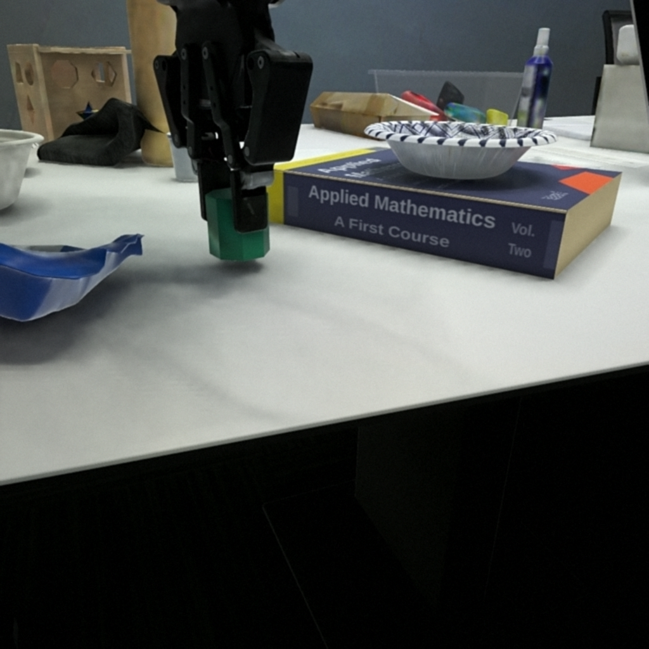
Is it the black cloth at (122, 133) or the patterned bowl at (494, 154) that's farther from the camera?
black cloth

the depth at the spray bottle at (530, 102), in cm? Digits only.
103.8

In this picture, how far from the camera is the blue snack bag at (49, 272), in cm? Digits only.
25.2

So how far away from us is the point at (477, 334) in this picture, in cm? Digits only.
29.5

Checking: how far is the point at (17, 38) from my camera right now, in cm? Digits only.
187.6

